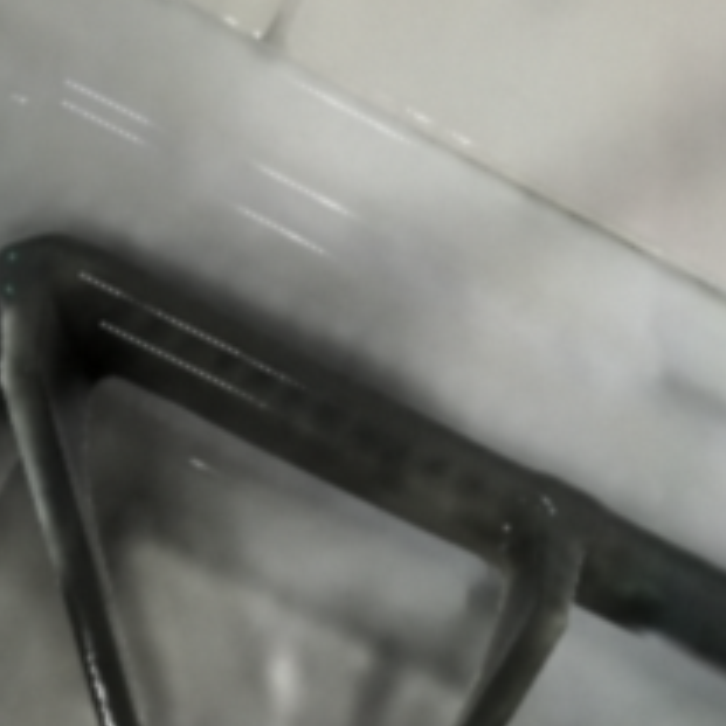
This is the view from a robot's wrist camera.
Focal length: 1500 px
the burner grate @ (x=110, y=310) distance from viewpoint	27.6 centimeters.
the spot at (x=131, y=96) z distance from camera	27.2 centimeters.
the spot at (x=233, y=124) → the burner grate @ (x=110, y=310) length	4.1 centimeters.
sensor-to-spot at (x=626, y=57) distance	26.8 centimeters.
